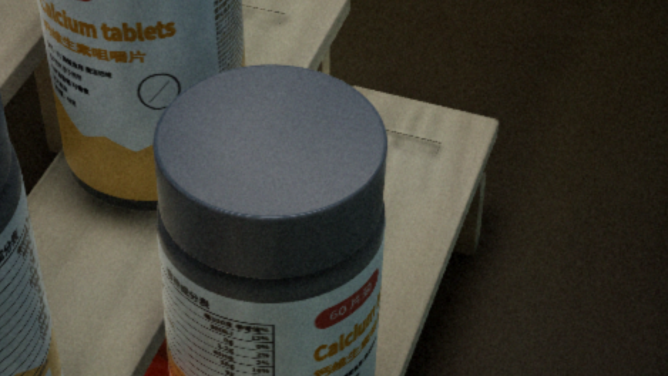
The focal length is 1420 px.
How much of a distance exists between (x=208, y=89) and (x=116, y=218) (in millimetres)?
81

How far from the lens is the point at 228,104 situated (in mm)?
320

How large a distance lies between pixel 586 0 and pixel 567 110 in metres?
0.073

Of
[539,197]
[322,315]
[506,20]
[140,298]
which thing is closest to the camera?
[322,315]

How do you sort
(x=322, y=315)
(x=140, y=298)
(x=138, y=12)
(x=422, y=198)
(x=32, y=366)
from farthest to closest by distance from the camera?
(x=422, y=198)
(x=140, y=298)
(x=138, y=12)
(x=322, y=315)
(x=32, y=366)

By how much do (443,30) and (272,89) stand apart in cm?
27.4

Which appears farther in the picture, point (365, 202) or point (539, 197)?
point (539, 197)

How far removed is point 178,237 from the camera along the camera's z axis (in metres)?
0.311

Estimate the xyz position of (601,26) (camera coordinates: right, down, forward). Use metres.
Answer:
(0.111, -0.067, 0.591)

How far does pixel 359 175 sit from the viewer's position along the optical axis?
0.304 m

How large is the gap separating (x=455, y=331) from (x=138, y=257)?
0.132 metres

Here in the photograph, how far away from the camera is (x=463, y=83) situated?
0.564m

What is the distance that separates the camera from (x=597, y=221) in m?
0.508

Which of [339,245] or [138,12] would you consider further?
[138,12]

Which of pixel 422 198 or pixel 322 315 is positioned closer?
pixel 322 315

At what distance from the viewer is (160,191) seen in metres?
0.311

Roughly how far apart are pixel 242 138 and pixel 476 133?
0.181 m

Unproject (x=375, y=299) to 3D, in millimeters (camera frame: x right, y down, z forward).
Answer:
(10, 26, 335)

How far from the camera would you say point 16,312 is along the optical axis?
0.285 meters

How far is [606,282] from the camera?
48.7 centimetres

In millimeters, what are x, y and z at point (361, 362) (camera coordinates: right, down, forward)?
(7, 42, 343)

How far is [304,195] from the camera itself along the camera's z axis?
0.299 metres
